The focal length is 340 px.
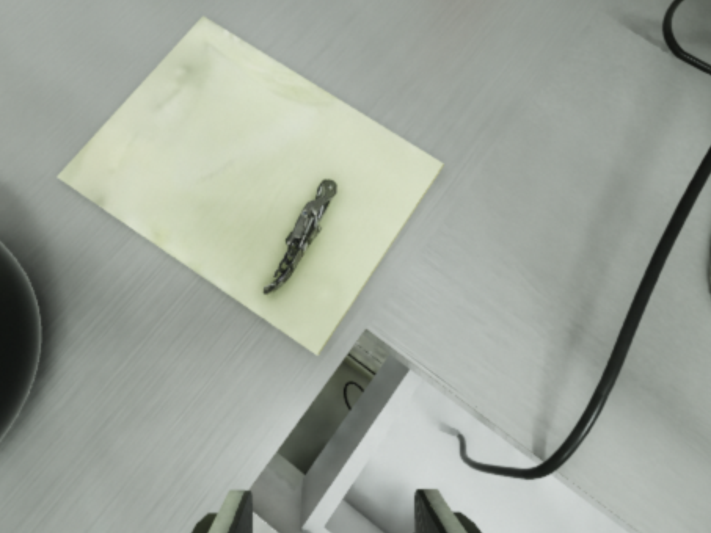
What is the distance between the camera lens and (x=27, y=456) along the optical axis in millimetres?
219

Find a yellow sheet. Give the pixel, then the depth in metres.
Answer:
(211, 166), 0.297 metres

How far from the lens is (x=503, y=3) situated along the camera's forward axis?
390mm

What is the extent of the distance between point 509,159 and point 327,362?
25.5cm

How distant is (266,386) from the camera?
10.20 inches

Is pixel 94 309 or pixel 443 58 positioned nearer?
pixel 94 309

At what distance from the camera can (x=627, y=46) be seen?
39.6 cm

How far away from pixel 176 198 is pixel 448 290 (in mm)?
252

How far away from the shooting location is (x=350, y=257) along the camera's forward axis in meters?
0.294

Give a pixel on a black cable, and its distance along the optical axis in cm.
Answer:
[573,441], 25.4 cm

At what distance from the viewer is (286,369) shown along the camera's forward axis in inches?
10.43

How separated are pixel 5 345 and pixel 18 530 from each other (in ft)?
0.481

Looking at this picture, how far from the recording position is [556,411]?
11.37 inches

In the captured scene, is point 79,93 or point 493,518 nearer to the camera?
point 79,93

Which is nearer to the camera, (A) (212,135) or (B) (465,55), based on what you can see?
(A) (212,135)

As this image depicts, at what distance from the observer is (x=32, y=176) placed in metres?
0.274

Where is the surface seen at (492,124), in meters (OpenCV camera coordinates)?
(0.126, -0.133, 0.351)

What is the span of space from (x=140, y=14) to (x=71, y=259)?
254mm

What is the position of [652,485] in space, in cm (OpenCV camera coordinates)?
(23.3, 17.7, 28.5)
